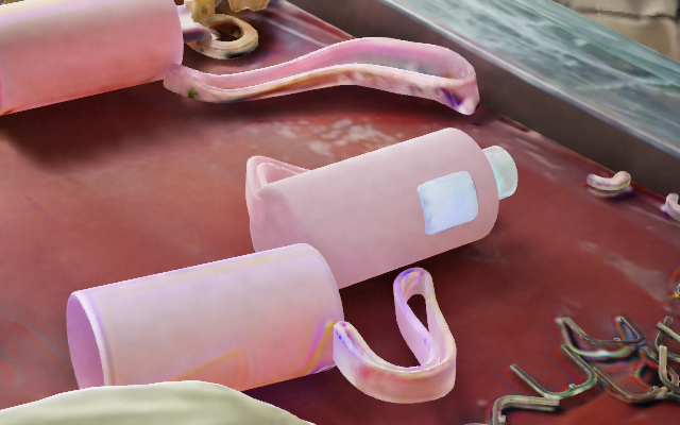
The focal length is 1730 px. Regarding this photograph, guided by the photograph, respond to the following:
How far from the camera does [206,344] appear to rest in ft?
1.287

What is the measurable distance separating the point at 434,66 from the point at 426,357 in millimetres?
153

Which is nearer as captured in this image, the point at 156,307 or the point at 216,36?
the point at 156,307

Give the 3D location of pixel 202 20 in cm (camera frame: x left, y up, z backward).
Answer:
(4.4, 6.1, -55.4)

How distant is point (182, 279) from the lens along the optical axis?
0.399 metres

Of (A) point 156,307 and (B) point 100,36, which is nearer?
(A) point 156,307

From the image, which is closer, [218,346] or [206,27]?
[218,346]

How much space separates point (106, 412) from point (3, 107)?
256 mm

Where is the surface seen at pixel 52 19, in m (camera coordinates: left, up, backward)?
(0.083, 0.056, -0.498)

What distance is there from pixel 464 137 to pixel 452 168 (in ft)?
0.041

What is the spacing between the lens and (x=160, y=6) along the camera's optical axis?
51.2 cm

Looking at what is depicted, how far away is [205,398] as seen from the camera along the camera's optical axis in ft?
0.859

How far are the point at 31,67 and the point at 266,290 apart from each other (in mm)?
131

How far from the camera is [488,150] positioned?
469mm

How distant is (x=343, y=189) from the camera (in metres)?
0.435

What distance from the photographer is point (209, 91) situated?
0.516 meters

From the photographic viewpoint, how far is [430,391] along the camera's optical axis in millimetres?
391
